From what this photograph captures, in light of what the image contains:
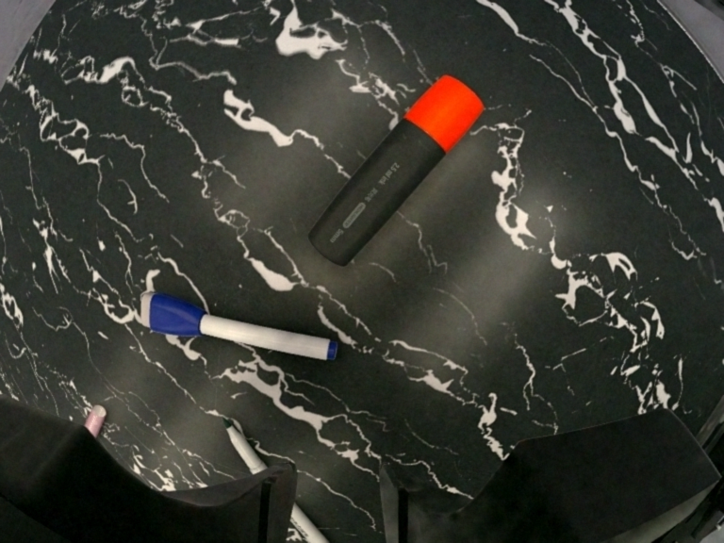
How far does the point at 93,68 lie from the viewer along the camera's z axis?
165mm

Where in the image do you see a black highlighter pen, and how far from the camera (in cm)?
(368, 195), 15.1 cm

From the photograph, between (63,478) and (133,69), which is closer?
(63,478)

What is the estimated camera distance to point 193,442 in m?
0.185

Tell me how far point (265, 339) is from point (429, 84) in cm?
15.5

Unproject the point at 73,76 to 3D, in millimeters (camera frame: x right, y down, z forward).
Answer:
(-221, -149, 166)

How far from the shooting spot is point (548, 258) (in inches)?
6.42

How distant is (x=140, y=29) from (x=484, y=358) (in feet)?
0.999

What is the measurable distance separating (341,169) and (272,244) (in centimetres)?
5.1

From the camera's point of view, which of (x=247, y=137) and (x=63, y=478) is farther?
(x=247, y=137)

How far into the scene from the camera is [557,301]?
16.5 centimetres

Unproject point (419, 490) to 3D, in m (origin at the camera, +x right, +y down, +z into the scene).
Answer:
(0.015, 0.057, 0.076)

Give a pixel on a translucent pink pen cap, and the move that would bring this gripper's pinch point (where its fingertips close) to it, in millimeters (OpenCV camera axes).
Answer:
(94,419), offset (-182, 35, 60)

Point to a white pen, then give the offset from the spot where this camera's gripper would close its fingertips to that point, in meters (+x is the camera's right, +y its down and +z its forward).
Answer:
(238,440), offset (-0.063, 0.028, 0.057)

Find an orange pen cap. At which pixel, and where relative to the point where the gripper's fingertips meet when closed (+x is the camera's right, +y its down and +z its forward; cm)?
(436,108), offset (4.2, -14.5, 2.6)

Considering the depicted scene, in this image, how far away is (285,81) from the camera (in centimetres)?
16.1

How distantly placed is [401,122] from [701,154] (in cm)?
22.5

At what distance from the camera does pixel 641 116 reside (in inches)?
5.93

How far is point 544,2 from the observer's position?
0.147 metres

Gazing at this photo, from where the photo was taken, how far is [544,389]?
0.170 metres

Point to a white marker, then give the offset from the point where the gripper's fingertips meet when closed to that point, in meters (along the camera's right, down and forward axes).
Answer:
[304, 349], offset (-0.019, -0.032, 0.047)

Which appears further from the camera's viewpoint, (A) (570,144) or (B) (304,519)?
(B) (304,519)
